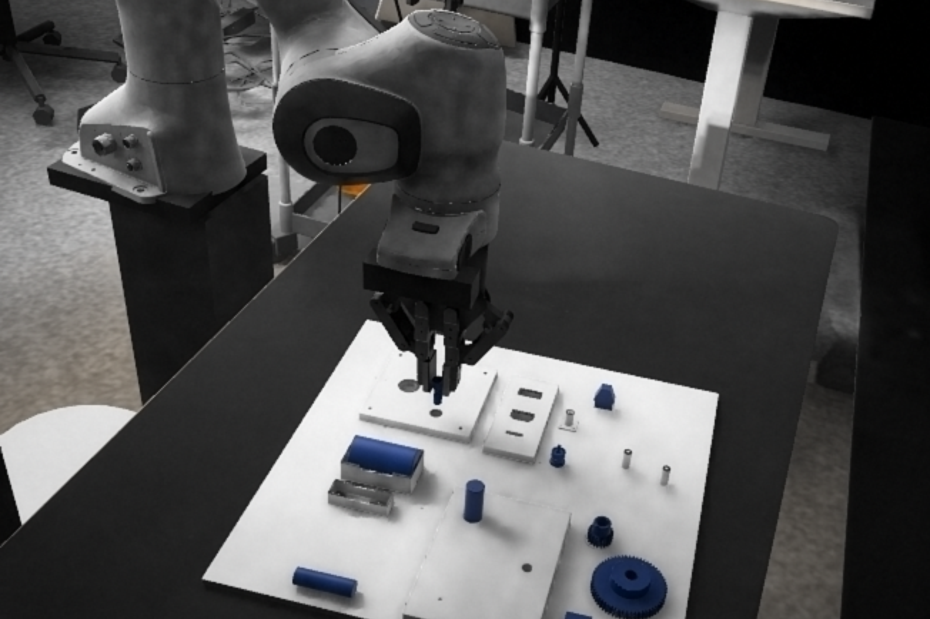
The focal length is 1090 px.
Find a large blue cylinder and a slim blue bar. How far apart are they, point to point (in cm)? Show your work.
Large blue cylinder: at (387, 462), depth ≈ 95.8 cm
Slim blue bar: at (334, 588), depth ≈ 86.0 cm
Gap across the image ≈ 9.5 cm
Depth gap = 95.8 - 86.0 = 9.8 cm
Straight-line distance = √(gap across the image² + depth gap²) = √(9.5² + 9.8²) = 13.6 cm
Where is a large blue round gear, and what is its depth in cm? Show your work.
Location: (634, 582)
Edges: (592, 578), (665, 597)
Span in the image = √((665 - 592)² + (597 - 578)²) = 75 px
Actual span ≈ 6.2 cm
Distance = focal length · actual span / span in the image = 1090 · 6.2 / 75 = 90.1 cm
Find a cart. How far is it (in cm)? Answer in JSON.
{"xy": [541, 120], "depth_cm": 264.9}
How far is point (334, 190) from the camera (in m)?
2.810
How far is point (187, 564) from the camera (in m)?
0.888
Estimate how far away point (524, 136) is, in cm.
229.5
